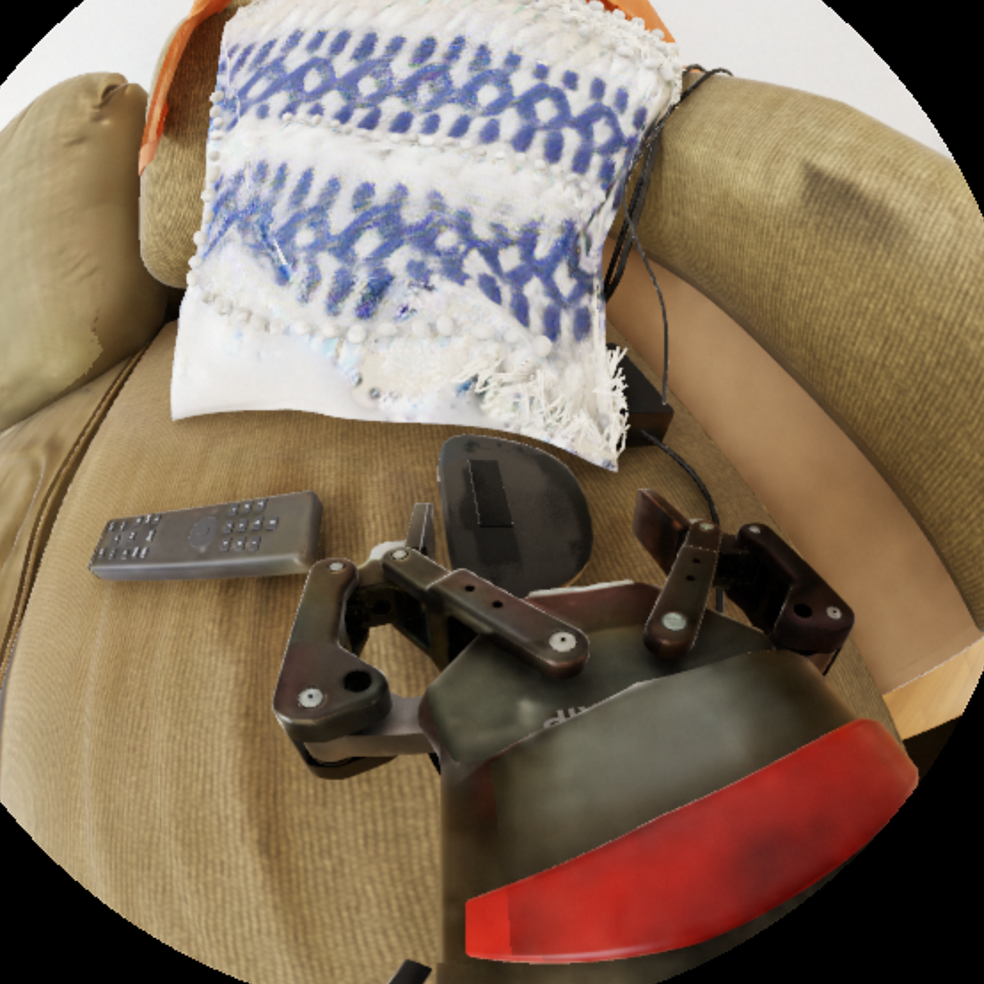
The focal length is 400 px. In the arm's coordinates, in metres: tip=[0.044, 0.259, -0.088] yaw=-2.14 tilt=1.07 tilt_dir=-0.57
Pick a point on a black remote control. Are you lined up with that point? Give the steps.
Black remote control: pixel (276, 535)
Going straight down, the gripper lands at: (531, 514)
Gap right in the picture ≈ -0.126 m
Gap up in the picture ≈ -0.002 m
Picture right, in the arm's axes = (cos(yaw), sin(yaw)) = (cos(-2.14), sin(-2.14)) = (-0.539, -0.842)
Picture up, in the arm's axes = (-sin(yaw), cos(yaw)) = (0.842, -0.539)
Move = gap right × picture right + gap up × picture up = -0.126 × (-0.539, -0.842) + (-0.002) × (0.842, -0.539) = (0.066, 0.107) m
Target = tip + move = (0.044, 0.259) + (0.066, 0.107) = (0.110, 0.366) m
Distance to move = √(0.066² + 0.107²) = 0.126 m
Lined up (within 0.02 m)? 0.126 ≥ 0.02, so no
